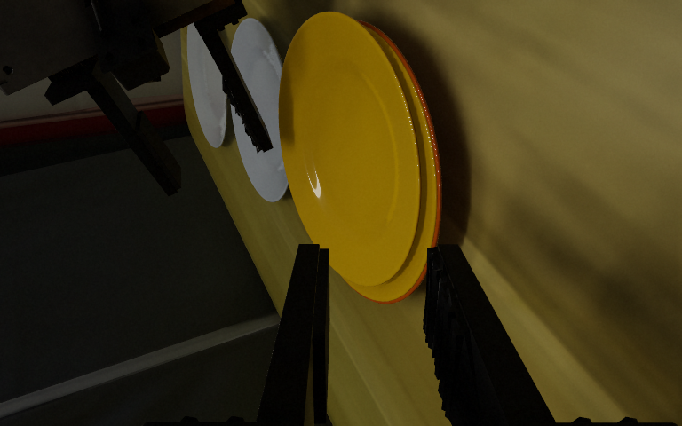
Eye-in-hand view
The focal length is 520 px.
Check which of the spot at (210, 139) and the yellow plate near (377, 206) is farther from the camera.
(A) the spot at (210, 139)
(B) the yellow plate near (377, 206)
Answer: A
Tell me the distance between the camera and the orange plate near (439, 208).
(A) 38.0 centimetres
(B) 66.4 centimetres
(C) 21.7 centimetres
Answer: C
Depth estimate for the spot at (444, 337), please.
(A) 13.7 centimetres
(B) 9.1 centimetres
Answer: A
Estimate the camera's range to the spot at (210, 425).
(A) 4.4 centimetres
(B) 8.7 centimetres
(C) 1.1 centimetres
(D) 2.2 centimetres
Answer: B
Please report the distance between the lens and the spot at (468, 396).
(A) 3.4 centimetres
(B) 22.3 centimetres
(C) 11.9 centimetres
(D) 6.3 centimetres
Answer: C
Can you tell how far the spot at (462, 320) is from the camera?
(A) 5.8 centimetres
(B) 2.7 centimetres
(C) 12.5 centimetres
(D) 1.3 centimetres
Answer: C
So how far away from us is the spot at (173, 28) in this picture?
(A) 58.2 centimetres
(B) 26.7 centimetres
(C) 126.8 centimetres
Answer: B
